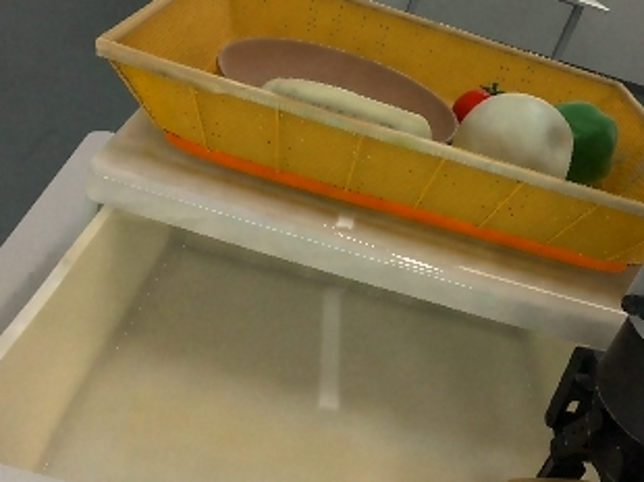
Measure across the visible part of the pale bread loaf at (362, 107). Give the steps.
True span ≈ 9.7 cm
Edges: (272, 80), (429, 127)
Span in pixels = √((429 - 272)² + (127 - 80)²) = 164 px
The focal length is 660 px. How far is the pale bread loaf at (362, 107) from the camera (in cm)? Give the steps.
Depth = focal length × true span / span in pixels = 660 × 9.7 / 164 = 39.0 cm
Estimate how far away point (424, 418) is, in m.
0.501
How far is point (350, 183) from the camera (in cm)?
43.0
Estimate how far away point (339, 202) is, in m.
0.443
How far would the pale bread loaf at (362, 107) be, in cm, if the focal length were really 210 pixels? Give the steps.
Depth = focal length × true span / span in pixels = 210 × 9.7 / 164 = 12.4 cm
